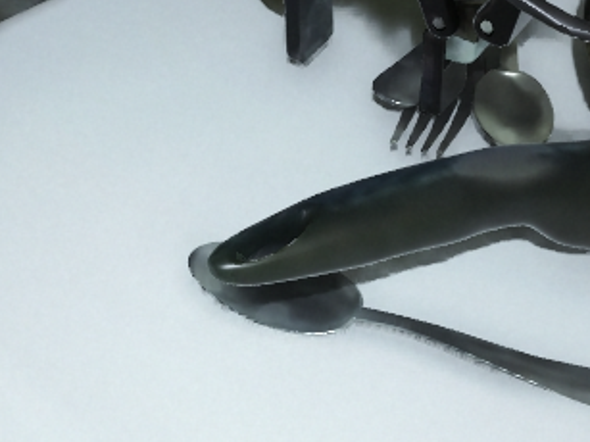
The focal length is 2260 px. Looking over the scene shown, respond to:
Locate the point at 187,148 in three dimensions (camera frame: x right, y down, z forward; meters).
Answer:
(-0.037, -0.025, 0.783)

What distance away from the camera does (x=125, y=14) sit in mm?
840

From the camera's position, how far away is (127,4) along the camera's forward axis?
0.844 metres

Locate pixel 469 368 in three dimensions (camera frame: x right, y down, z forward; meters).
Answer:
(0.055, 0.046, 0.709)

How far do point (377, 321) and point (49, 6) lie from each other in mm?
210

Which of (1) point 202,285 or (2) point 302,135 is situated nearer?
(1) point 202,285

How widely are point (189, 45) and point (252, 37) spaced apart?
0.077 ft

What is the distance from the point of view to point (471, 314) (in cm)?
72.6

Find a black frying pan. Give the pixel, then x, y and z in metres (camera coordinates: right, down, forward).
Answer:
[366,229], at (0.021, 0.003, 0.666)

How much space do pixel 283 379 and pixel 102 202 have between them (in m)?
0.101

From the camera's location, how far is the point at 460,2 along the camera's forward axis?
747 millimetres

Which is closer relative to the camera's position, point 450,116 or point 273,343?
point 273,343

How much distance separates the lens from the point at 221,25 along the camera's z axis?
0.833 m

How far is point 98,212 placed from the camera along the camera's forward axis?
0.761 m

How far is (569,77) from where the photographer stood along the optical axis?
81.1cm

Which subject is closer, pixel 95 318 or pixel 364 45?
pixel 95 318

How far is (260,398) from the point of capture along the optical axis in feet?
2.297

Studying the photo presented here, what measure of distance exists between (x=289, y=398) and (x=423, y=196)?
0.078m
